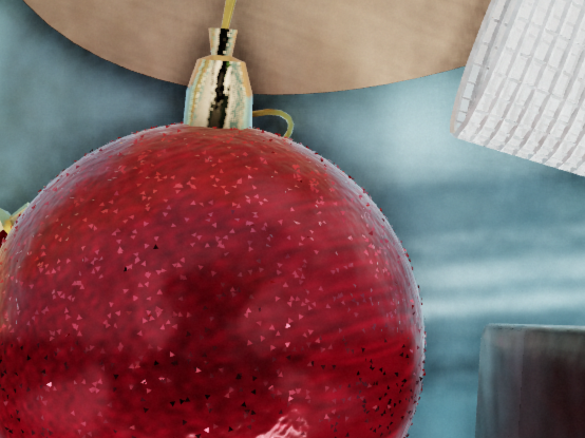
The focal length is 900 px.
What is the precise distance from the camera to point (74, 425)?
7.1cm

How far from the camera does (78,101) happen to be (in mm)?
103

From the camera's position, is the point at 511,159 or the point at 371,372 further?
the point at 511,159

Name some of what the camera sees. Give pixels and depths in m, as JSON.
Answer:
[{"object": "red ball ornament", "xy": [233, 271], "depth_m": 0.071}]

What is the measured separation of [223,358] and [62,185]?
0.077ft

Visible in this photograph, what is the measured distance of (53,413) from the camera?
72 mm

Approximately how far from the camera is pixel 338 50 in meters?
0.095

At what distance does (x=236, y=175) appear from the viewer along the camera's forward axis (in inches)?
3.00

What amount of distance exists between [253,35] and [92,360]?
4.1cm

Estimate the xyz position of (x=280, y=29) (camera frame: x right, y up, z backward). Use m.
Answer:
(-0.001, 0.020, -0.094)

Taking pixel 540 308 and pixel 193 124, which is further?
pixel 540 308

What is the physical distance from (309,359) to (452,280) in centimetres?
4.6

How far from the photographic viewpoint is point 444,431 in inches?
4.33

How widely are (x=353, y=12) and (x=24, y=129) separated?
0.041m

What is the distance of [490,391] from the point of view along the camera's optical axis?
0.280 ft

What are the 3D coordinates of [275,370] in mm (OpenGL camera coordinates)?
(-1, -12, -70)

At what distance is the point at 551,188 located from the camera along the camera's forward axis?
0.107 metres
